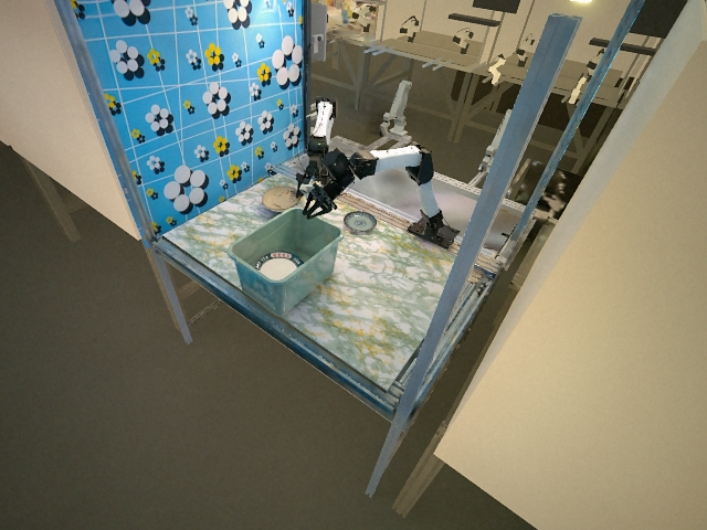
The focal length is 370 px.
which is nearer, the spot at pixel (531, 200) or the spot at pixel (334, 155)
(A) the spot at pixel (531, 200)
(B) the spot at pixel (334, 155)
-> B
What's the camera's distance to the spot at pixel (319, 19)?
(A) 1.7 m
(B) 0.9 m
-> A
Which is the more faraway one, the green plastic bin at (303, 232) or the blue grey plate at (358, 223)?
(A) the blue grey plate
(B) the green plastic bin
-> A
